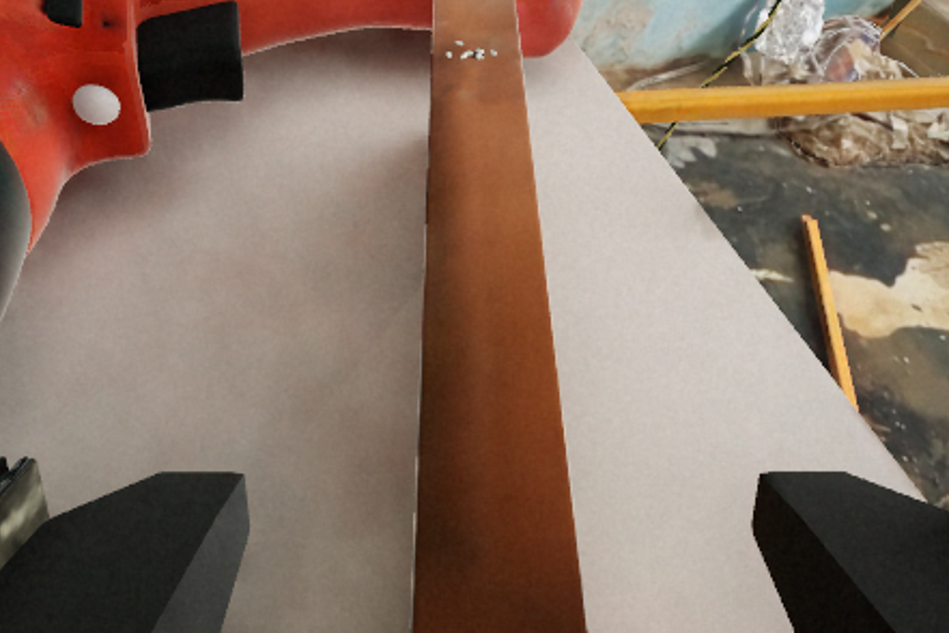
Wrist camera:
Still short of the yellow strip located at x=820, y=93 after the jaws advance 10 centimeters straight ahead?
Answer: Yep.
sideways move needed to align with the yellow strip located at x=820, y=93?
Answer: Right 13.0 centimeters.
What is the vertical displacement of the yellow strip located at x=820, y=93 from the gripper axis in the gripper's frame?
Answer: Up 1.3 centimeters.
